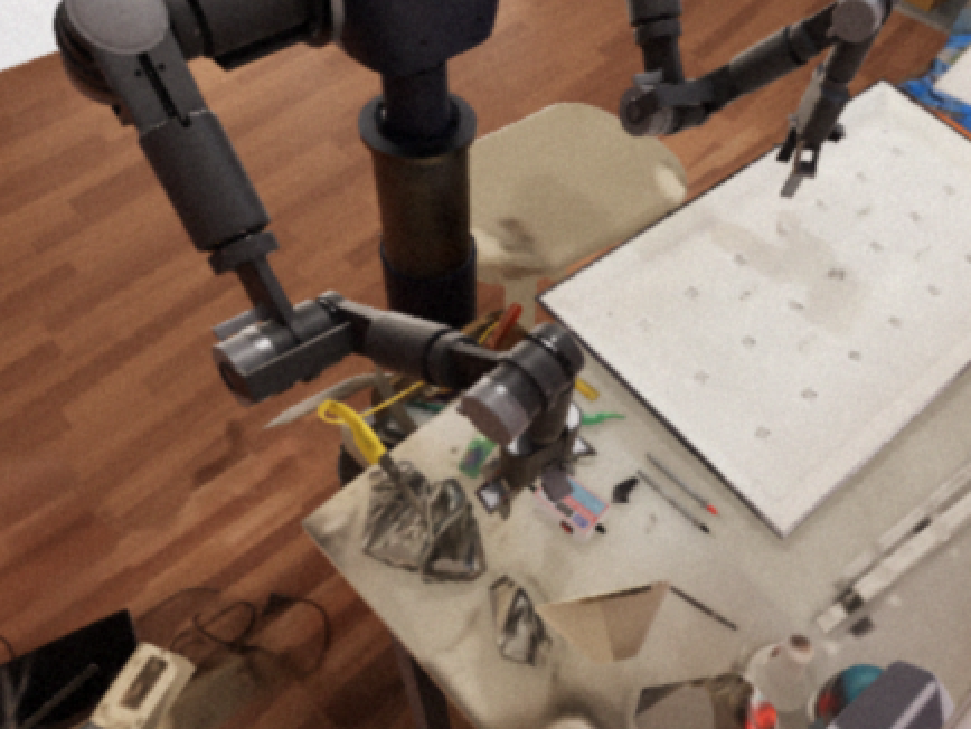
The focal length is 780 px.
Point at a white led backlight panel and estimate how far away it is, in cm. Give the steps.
Pixel: (822, 276)
Edge pixels: (732, 172), (939, 394)
Apparent span = √((939 − 732)² + (394 − 172)²) = 304 px
Actual span ≈ 52.8 cm
Depth = focal length × actual span ÷ apparent span = 780 × 52.8 ÷ 304 = 135.5 cm
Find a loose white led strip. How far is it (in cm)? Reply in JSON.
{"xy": [909, 555], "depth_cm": 105.4}
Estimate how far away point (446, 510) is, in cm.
99.6
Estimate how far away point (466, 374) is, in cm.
72.4
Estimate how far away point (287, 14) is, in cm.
90.8
